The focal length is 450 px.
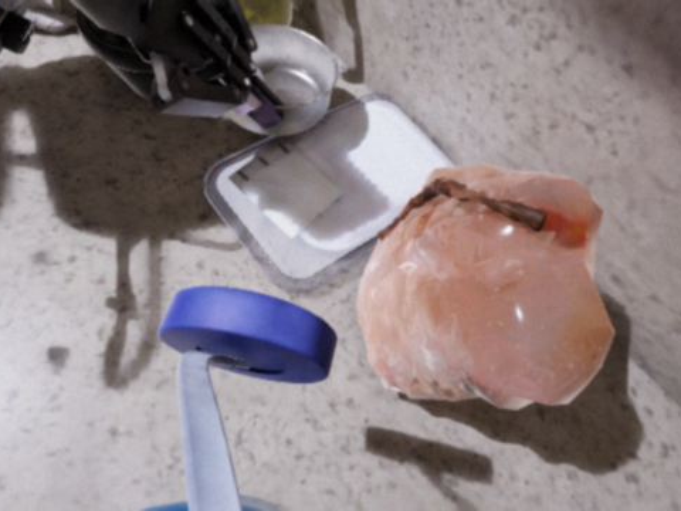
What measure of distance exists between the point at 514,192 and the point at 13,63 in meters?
0.454

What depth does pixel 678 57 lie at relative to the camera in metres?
0.252

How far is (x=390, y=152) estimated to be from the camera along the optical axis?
427 mm

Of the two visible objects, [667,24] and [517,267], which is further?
[667,24]

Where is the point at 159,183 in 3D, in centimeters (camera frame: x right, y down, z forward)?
(-15.4, -6.1, 38.4)

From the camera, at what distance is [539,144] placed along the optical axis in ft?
1.150

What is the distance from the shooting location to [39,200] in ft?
1.173

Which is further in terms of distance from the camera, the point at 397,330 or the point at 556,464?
the point at 556,464

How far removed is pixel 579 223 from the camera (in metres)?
0.236

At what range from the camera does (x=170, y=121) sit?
16.38 inches

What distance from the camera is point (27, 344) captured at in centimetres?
30.8

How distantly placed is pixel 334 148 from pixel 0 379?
0.309 metres

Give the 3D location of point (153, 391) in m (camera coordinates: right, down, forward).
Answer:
(-0.128, 0.093, 0.308)

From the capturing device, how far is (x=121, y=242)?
354 mm

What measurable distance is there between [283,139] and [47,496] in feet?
1.031

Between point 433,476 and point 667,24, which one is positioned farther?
point 433,476

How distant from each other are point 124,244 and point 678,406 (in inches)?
18.74

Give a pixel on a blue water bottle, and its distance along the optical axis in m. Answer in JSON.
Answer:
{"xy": [199, 405], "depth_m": 0.097}
